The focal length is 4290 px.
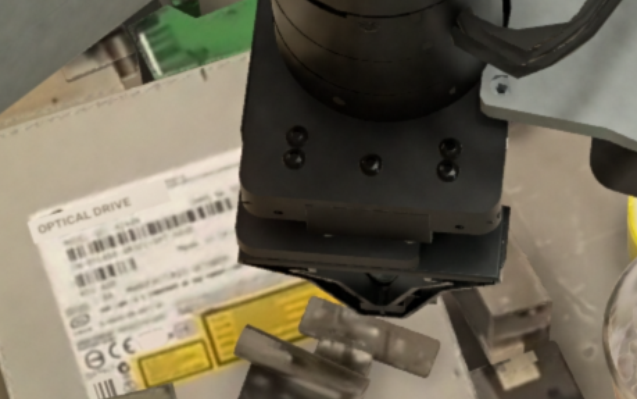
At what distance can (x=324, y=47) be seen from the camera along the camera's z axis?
1033 millimetres

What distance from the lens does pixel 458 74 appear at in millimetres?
1050

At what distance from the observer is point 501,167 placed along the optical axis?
1.05 meters

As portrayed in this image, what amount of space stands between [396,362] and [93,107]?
0.392 ft

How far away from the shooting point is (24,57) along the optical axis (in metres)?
0.84

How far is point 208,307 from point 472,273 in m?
0.18

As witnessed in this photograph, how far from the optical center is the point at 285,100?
3.491 feet

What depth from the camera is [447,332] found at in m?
1.24

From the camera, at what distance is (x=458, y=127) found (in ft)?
3.47

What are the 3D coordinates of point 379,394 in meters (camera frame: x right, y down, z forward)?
(0.017, 0.056, 1.229)

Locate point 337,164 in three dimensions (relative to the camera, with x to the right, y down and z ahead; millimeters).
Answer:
(5, -9, 1056)

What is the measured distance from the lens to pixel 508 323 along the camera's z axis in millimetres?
1230

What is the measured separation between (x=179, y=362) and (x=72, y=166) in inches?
2.71

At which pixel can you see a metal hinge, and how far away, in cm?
(343, 359), 122.6 cm
